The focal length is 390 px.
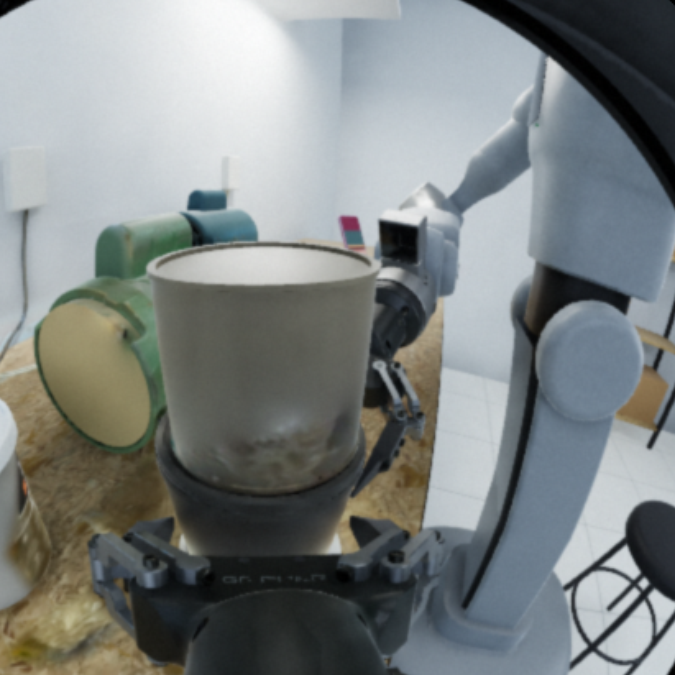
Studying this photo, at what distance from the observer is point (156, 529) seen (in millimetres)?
144

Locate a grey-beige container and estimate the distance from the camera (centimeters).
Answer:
[268, 332], 13.6 centimeters

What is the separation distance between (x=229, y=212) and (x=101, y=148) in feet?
1.149

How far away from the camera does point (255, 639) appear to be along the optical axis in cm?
5.6

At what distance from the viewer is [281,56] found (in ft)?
4.457

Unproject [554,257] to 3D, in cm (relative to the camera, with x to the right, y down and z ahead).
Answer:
(26.5, -10.5, 42.7)

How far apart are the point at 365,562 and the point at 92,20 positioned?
0.985m

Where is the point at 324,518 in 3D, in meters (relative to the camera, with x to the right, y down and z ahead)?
(-0.005, 0.090, 0.182)

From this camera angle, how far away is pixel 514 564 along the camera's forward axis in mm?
534

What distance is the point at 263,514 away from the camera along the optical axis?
158mm

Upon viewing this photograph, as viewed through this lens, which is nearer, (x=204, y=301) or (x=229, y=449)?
(x=204, y=301)

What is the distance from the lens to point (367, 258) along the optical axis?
0.187 meters

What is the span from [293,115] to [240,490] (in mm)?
1788

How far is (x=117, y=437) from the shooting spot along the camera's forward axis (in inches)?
12.36

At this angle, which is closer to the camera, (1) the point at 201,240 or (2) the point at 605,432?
(2) the point at 605,432

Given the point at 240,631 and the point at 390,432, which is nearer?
the point at 240,631

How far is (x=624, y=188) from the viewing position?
1.149 feet

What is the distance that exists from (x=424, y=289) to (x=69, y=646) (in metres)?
0.405
